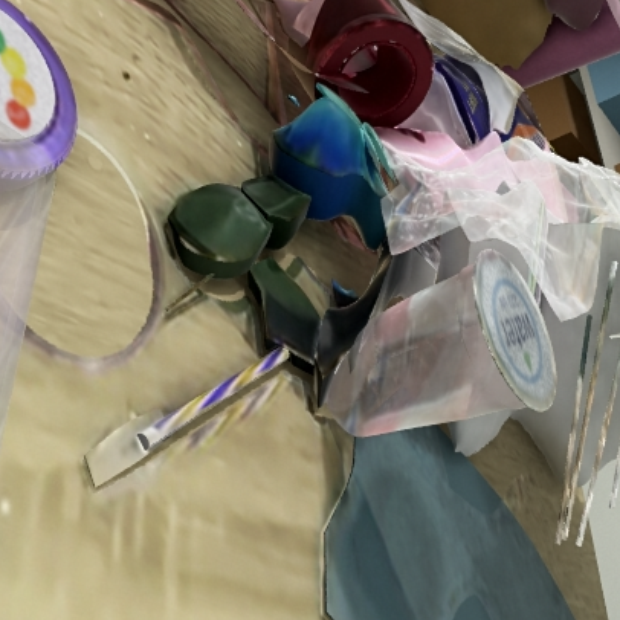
What's the camera's distance to the translucent plastic tub at pixel x=385, y=379 (cm)?
Answer:
approx. 35 centimeters
I'm wondering how far the blue artificial flower at pixel x=310, y=162 is from the dark green leaves at pixel x=219, y=223. Measure in cm.
Answer:
approx. 6 centimeters
So how far is the translucent plastic tub at pixel x=385, y=379 from pixel x=338, y=185 (cm)?
Answer:
approx. 9 centimeters
Does the blue artificial flower at pixel x=310, y=162 sit beyond the 21 centimeters mark from the camera?
Answer:
yep
